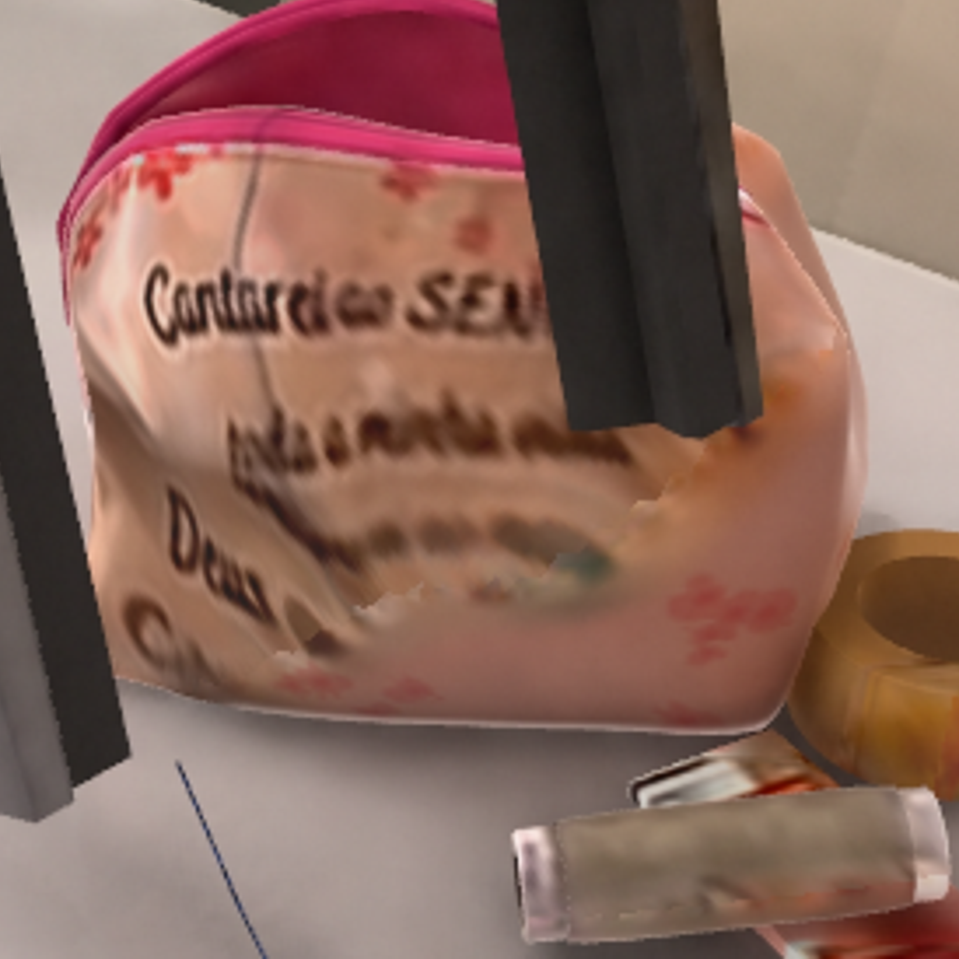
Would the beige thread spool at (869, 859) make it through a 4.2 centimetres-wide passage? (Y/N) Y.
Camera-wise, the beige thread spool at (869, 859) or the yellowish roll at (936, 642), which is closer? beige thread spool
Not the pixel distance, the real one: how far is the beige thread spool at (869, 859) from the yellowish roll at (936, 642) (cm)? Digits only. 7.4
